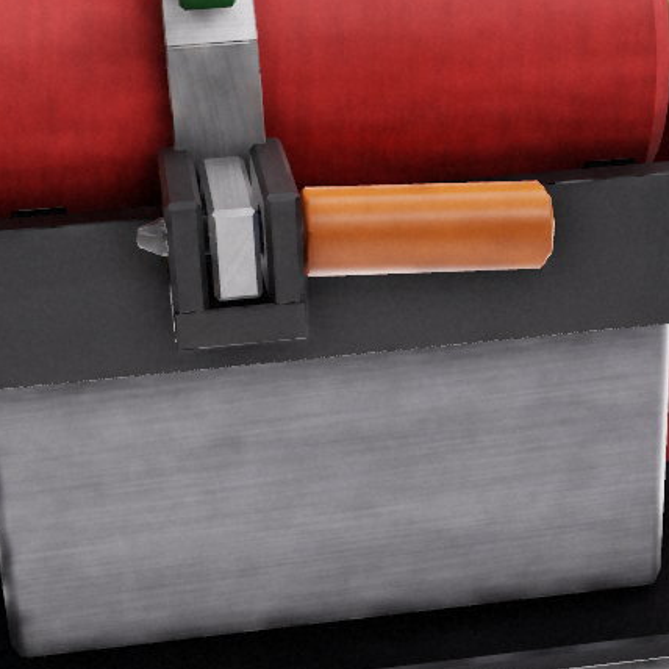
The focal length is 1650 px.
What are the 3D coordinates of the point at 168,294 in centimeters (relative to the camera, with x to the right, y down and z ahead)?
(-3.0, -0.7, 29.7)

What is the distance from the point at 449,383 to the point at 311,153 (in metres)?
0.059

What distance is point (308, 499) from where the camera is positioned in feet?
1.103

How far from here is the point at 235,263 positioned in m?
0.268

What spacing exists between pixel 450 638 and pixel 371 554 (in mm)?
25

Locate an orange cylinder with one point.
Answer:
[357, 241]

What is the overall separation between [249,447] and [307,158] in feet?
0.208

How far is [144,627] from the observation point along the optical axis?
344mm

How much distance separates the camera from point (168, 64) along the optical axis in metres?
0.282

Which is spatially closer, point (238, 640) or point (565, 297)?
point (565, 297)

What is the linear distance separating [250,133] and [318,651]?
0.382ft

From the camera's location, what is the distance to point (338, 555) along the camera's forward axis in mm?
343

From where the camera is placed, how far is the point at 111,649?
1.141 feet

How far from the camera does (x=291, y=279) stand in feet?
0.889

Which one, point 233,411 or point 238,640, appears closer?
point 233,411

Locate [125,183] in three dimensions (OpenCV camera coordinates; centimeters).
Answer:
(-3.8, -2.7, 29.7)

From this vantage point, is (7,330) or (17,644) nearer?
(7,330)

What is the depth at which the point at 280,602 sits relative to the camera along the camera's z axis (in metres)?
0.346
